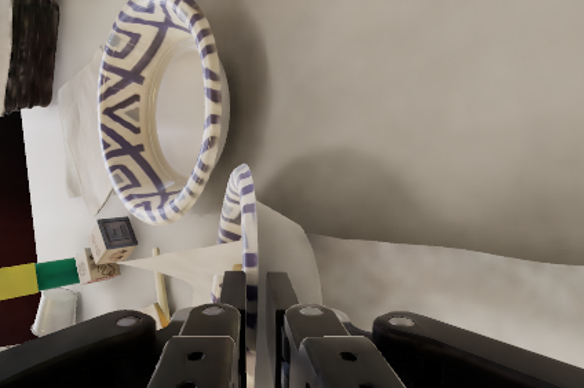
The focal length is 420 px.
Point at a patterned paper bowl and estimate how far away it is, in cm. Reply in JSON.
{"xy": [164, 47], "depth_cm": 30.1}
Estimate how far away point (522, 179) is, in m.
0.152
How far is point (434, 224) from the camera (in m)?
0.177
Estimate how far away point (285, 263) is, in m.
0.157
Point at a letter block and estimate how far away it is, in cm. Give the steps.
Position in the image: (103, 242)
Edge pixels: (89, 246), (133, 232)
Size in pixels = √((133 - 89)² + (246 - 232)²) = 46 px
Actual size ≈ 4.1 cm
Distance = focal length × actual size / size in pixels = 420 × 4.1 / 46 = 37.4 cm
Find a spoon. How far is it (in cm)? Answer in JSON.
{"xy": [163, 302], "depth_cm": 33.7}
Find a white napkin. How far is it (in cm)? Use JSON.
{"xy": [73, 189], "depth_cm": 46.6}
